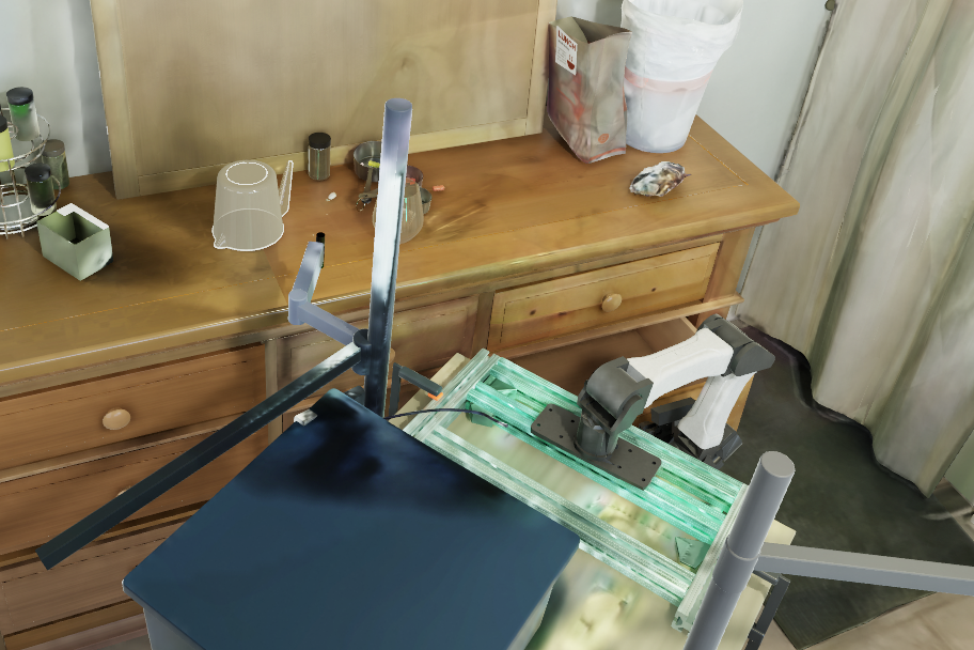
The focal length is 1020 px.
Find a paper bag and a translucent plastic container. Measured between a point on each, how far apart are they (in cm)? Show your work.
Paper bag: pixel (588, 68), depth ≈ 202.8 cm
Translucent plastic container: pixel (245, 211), depth ≈ 178.8 cm
Difference in the image plane ≈ 69.7 cm
Depth difference = 202.8 - 178.8 = 24.0 cm
Straight-line distance = sqrt(difference in the image plane^2 + depth difference^2) = sqrt(69.7^2 + 24.0^2) = 73.7 cm
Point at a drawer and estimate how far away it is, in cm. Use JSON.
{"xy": [674, 272], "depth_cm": 212.8}
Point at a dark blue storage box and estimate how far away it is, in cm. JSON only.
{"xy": [293, 608], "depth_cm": 116.6}
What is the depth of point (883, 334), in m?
2.579
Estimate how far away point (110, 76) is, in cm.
179.7
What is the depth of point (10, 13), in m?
1.771
